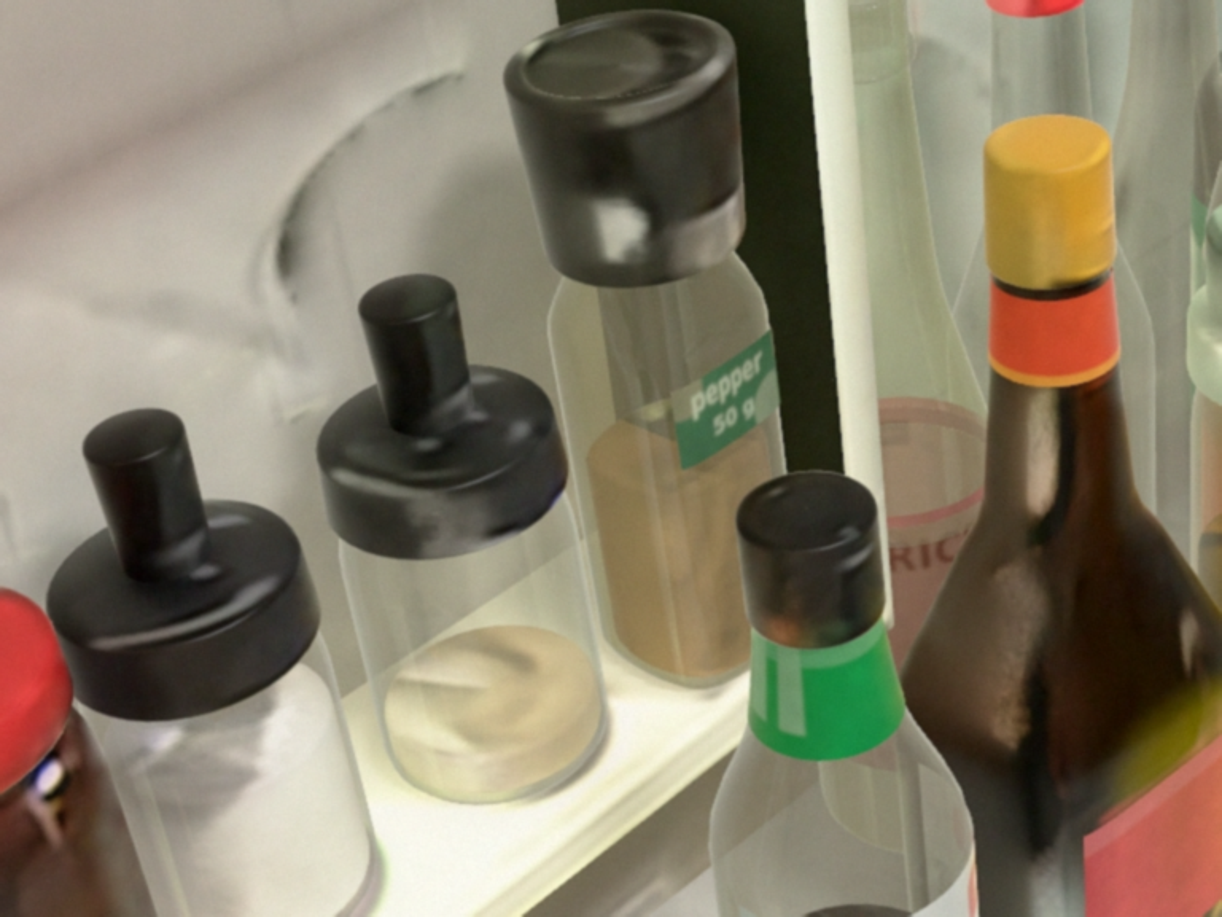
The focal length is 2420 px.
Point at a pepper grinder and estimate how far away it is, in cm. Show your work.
Location: (670, 456)
Endpoints: (610, 12), (728, 681)
Apparent size = sqrt((728 - 610)^2 + (681 - 12)^2) = 679 px
Actual size: about 18.3 cm
Distance = focal length * actual size / apparent size = 2420 * 18.3 / 679 = 65.2 cm
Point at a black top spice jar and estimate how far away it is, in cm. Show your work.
Location: (468, 605)
Endpoints: (340, 567), (572, 509)
Apparent size = sqrt((572 - 340)^2 + (567 - 509)^2) = 239 px
Actual size: about 6.1 cm
Distance = focal length * actual size / apparent size = 2420 * 6.1 / 239 = 61.8 cm
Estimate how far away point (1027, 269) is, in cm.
61.8
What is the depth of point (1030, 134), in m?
0.618
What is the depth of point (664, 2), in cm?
62.8
